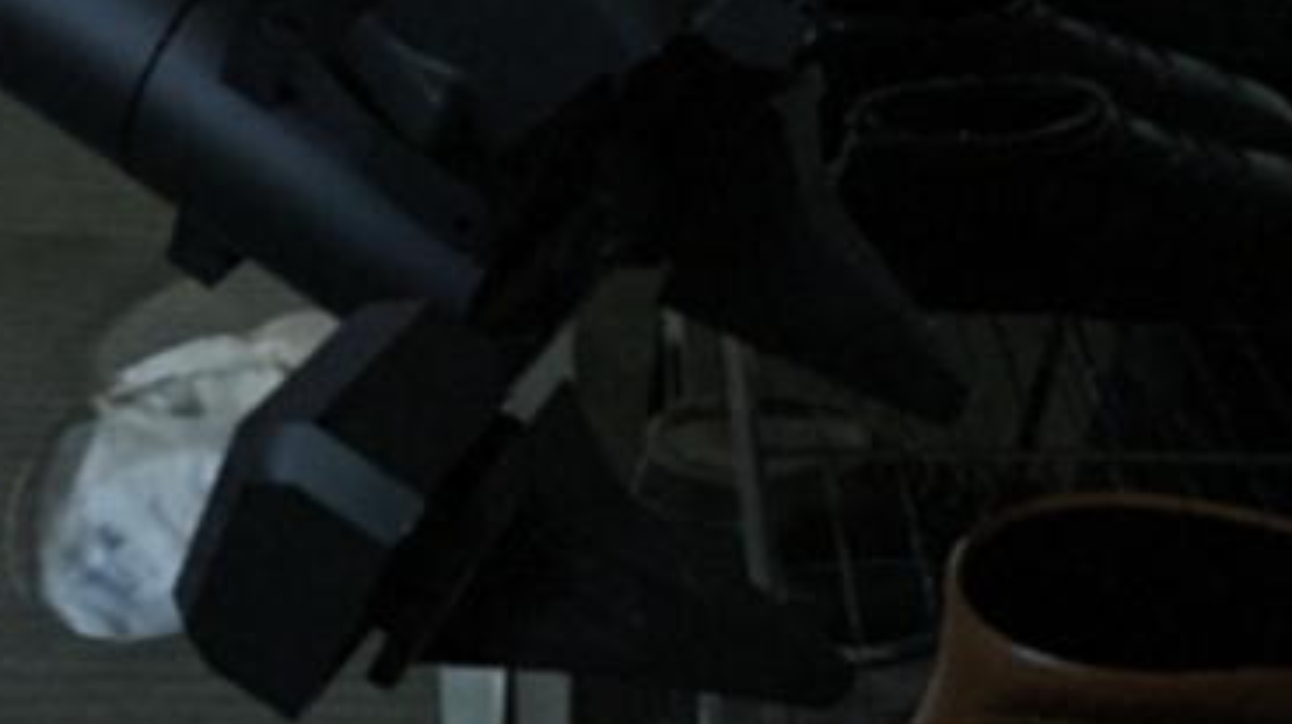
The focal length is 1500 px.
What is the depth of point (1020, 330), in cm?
160.5
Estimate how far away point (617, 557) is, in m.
0.237
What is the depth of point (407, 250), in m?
0.258
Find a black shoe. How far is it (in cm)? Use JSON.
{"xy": [1087, 187], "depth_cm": 61.1}
